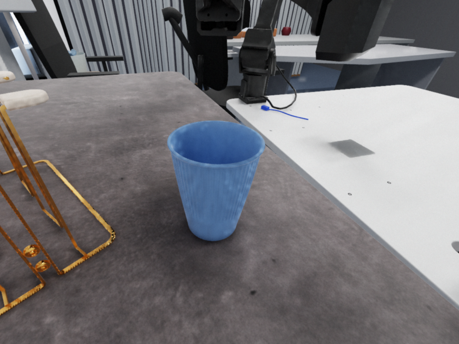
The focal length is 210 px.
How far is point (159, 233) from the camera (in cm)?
23.8
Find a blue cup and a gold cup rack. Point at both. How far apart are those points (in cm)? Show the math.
Blue cup: at (211, 153), depth ≈ 23.2 cm
Gold cup rack: at (9, 100), depth ≈ 13.4 cm
Gap in the image plane ≈ 13.2 cm
Depth gap = 23.2 - 13.4 = 9.8 cm
Total distance = sqrt(gap in the image plane^2 + depth gap^2) = sqrt(13.2^2 + 9.8^2) = 16.4 cm
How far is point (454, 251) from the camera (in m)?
0.230
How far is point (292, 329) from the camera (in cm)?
16.7
